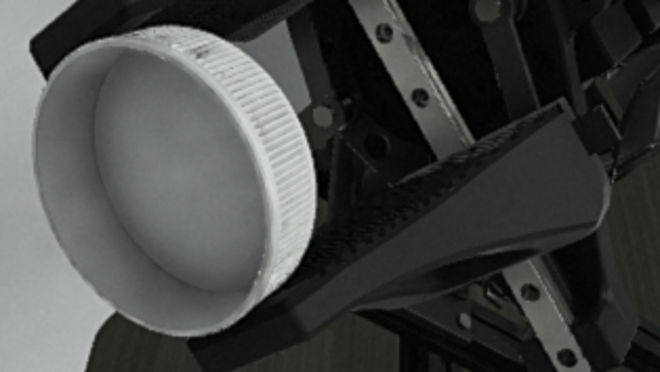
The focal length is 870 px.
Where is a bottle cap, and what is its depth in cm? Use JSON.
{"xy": [196, 188], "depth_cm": 12.0}
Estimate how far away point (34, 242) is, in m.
0.41
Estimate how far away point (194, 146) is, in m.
0.12
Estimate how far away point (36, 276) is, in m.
0.40
